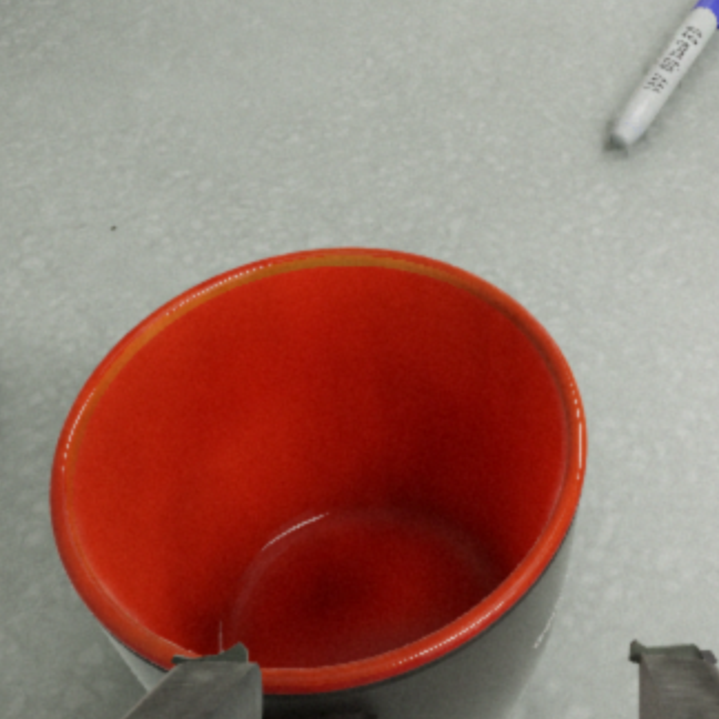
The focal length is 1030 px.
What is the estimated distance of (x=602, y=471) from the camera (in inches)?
10.50

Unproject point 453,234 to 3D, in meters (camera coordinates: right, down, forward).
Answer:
(0.031, -0.040, 0.331)

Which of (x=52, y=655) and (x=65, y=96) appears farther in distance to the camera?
(x=65, y=96)

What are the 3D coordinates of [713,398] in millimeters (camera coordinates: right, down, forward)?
(98, 11, 277)

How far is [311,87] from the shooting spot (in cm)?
39.1

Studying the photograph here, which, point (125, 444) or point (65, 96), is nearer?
point (125, 444)

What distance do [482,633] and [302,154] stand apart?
242 mm

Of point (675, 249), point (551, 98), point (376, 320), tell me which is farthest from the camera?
point (551, 98)

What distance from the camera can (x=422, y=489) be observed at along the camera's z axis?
9.83 inches

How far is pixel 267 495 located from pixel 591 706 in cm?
8.6

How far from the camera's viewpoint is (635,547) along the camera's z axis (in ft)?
0.83

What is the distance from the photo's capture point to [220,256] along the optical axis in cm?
33.4

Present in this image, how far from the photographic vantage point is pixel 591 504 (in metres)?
0.26

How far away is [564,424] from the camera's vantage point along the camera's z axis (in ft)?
0.58

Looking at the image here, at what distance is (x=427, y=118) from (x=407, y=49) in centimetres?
4.7

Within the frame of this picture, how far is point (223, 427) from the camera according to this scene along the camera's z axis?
225 mm

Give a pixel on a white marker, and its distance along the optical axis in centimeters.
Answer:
(624, 136), 34.2 centimeters

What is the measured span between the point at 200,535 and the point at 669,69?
0.789 feet
